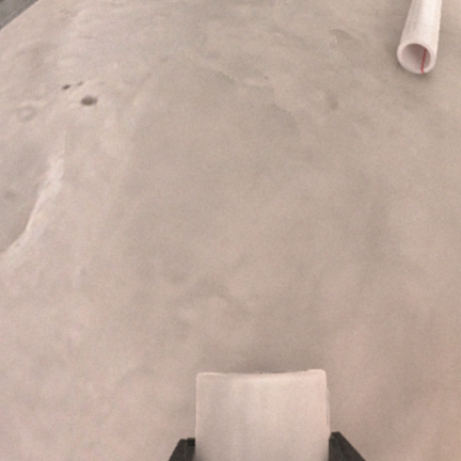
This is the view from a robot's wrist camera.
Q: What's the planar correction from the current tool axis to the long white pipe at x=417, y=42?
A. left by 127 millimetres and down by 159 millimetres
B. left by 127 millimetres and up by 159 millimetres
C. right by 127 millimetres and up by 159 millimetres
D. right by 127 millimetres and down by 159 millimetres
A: C
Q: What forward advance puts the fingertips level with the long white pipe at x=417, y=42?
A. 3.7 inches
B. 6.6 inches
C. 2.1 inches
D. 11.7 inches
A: B
